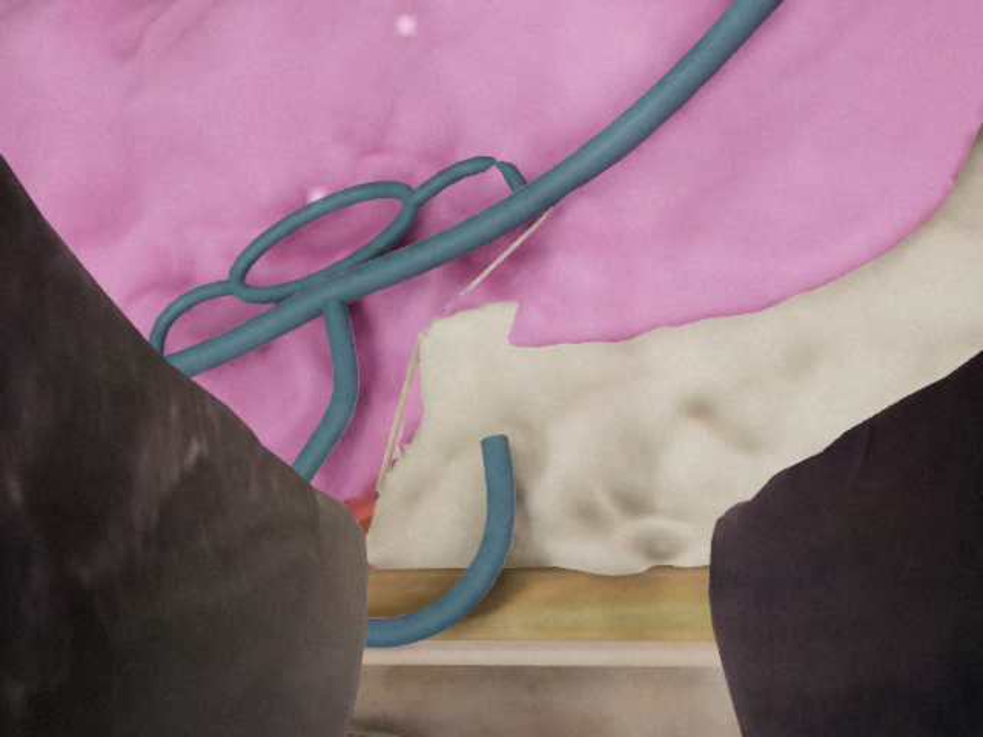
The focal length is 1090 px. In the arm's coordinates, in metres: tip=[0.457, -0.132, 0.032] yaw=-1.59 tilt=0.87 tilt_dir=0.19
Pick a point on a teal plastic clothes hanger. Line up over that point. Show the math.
Teal plastic clothes hanger: at (549, 188)
Where the gripper would land: (659, 636)
Offset right in the image ≈ -0.018 m
Offset up in the image ≈ 0.096 m
Image right, in the arm's axes = (cos(yaw), sin(yaw)) = (cos(-1.59), sin(-1.59)) = (-0.019, -1.000)
Image up, in the arm's axes = (-sin(yaw), cos(yaw)) = (1.000, -0.019)
Move = offset right × image right + offset up × image up = -0.018 × (-0.019, -1.000) + 0.096 × (1.000, -0.019) = (0.096, 0.016) m
New position = tip + move = (0.457, -0.132) + (0.096, 0.016) = (0.553, -0.116) m
Length of the move = √(0.096² + 0.016²) = 0.097 m
Lined up to begin with (within 0.02 m)? 0.097 ≥ 0.02, so no
